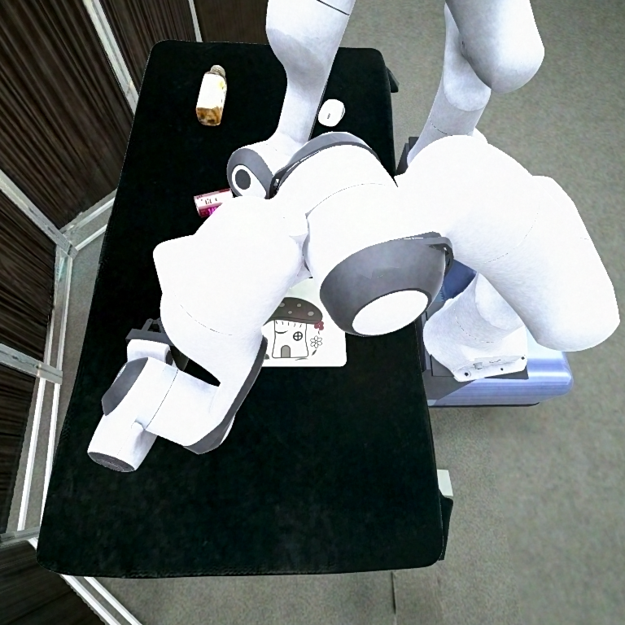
Distance from camera: which is greater, the white mouse at pixel 333,116 or the spot at pixel 331,297? Answer in a sentence.

Depth comparison of the white mouse at pixel 333,116 and the spot at pixel 331,297: the farther is the white mouse at pixel 333,116.

What distance is the drink bottle at pixel 217,84 from the camera at (millimeters)? Answer in a sentence.

From the look of it, the drink bottle at pixel 217,84 is 1041 mm from the camera.

Which sits further from the lens, the spot at pixel 170,294 or the spot at pixel 198,205? Answer in a sentence.

Between the spot at pixel 198,205 and the spot at pixel 170,294, the greater distance from the camera belongs to the spot at pixel 198,205.

Depth reading at the spot at pixel 183,427 (millimeters)? Answer in a sentence.

The depth at the spot at pixel 183,427 is 542 mm.

The spot at pixel 72,254 and the spot at pixel 572,305: which of them is farther from the lens? Answer in a sentence.

Of the spot at pixel 72,254 and the spot at pixel 572,305, the camera is farther from the spot at pixel 72,254.

Is the spot at pixel 134,421 less than 1300 mm from the camera?

Yep

